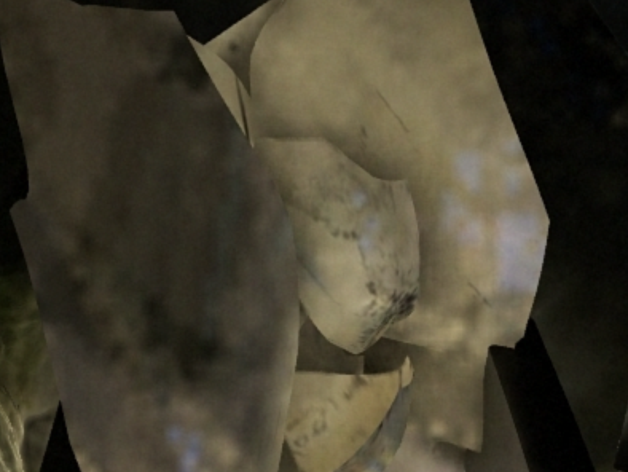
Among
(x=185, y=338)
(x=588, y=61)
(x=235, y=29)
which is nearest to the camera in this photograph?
(x=185, y=338)

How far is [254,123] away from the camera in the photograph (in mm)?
97

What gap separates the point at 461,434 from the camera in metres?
0.096

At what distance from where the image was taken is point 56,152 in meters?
0.063

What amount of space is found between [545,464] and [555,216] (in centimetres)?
24.8

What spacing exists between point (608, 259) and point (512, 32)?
0.347ft

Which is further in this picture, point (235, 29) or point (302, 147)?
point (235, 29)

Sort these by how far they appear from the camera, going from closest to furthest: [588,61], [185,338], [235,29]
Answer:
[185,338]
[235,29]
[588,61]

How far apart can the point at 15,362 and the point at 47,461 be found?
640 millimetres

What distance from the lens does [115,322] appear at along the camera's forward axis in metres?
0.059

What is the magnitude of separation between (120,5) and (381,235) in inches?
14.88

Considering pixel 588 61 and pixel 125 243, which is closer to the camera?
pixel 125 243

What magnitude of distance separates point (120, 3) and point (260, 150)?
374 mm

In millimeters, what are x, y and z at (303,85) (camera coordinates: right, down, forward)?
(-1, -20, 97)

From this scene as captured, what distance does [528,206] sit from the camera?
0.081 m

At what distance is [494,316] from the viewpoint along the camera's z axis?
0.090 m

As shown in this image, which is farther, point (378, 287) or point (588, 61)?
point (588, 61)

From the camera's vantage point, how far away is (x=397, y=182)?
3.18 inches

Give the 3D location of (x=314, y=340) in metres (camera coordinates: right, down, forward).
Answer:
(0.000, 0.014, 0.095)

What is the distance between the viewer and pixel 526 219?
8.2cm

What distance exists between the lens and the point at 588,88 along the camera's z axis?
29.4cm

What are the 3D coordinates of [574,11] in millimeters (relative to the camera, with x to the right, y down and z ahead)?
(103, -89, 306)

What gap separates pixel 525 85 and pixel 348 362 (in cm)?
25.7
